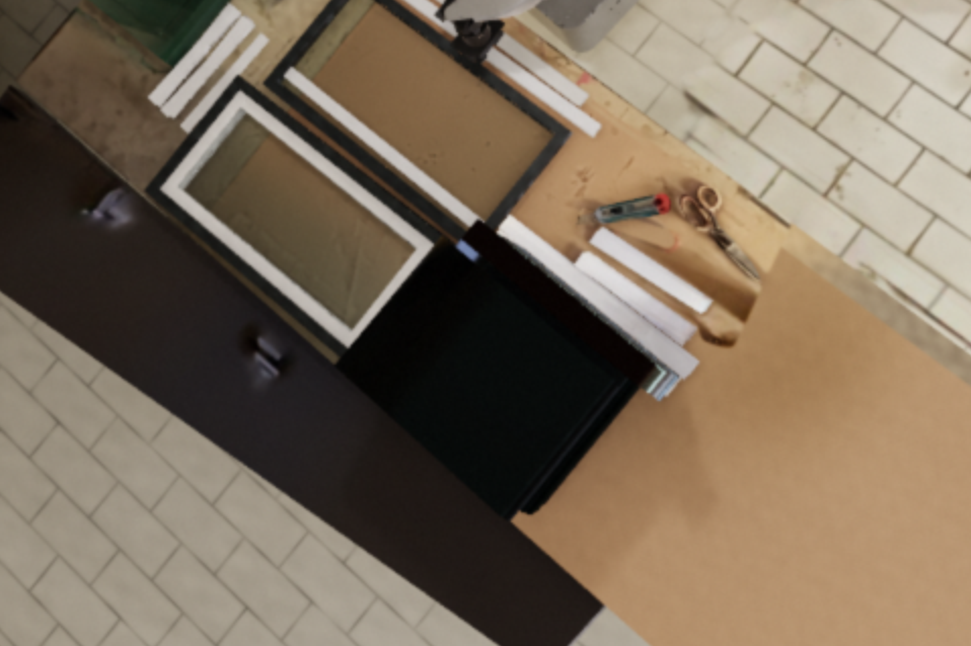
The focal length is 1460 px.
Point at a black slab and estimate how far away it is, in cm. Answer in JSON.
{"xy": [519, 270], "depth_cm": 258.0}
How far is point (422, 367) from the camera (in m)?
2.609
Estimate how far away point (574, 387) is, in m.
2.540
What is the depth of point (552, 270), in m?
2.913
